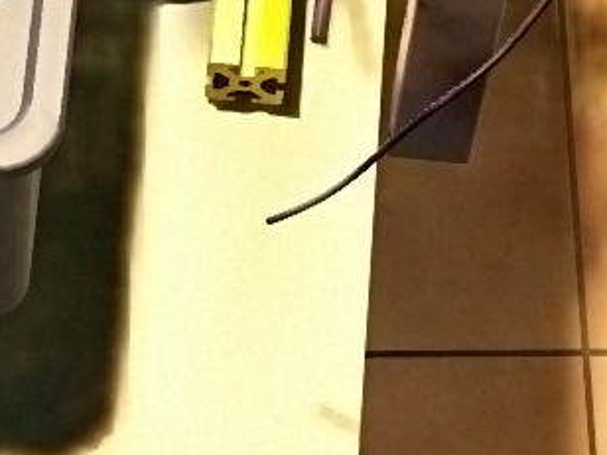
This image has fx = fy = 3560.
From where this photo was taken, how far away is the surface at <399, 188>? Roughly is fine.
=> 2.7 meters
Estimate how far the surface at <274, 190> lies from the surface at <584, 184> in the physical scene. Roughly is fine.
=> 0.9 meters
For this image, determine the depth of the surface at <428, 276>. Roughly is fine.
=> 2.7 meters
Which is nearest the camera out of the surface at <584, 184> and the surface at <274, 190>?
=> The surface at <274, 190>
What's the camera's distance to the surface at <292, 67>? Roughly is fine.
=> 1.8 meters
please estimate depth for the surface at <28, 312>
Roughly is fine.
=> 1.8 meters
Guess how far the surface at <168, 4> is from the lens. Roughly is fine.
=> 1.9 meters
